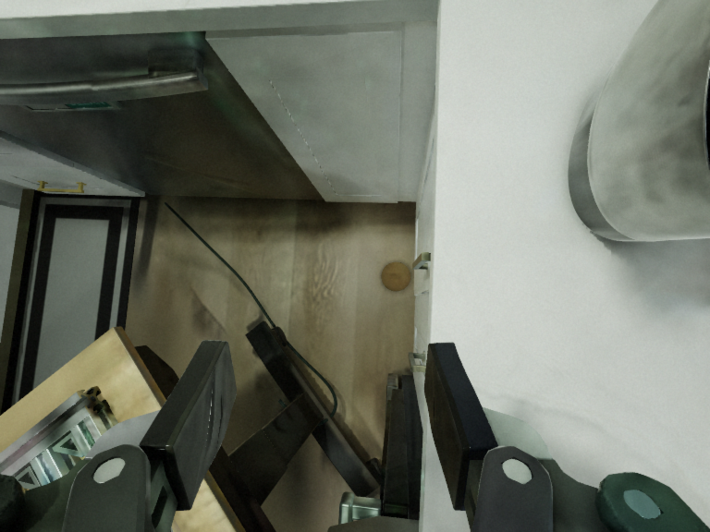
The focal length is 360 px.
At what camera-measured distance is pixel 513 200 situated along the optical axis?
308 millimetres

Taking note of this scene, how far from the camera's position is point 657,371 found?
28.2cm

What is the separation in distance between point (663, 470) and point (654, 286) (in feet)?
0.46

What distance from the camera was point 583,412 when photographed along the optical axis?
0.29 m

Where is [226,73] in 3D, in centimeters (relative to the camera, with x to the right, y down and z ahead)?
(-18.2, -27.2, 51.2)

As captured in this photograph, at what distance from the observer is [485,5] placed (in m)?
0.33

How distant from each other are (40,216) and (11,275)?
24.1 centimetres

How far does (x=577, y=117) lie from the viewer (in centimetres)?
30.8

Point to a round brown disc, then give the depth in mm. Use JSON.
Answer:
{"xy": [395, 271], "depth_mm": 1216}

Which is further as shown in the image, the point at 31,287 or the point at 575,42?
the point at 31,287

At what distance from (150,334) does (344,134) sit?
1.08m

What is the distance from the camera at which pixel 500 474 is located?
0.217 feet

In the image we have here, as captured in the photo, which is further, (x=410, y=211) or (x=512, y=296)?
(x=410, y=211)

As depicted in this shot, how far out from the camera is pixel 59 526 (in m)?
0.06

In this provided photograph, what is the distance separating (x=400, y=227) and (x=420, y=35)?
2.711 feet

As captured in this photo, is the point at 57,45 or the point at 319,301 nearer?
the point at 57,45

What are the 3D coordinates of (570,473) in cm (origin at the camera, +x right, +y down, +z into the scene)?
(16.8, 16.1, 28.3)

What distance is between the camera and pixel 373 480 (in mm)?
1050
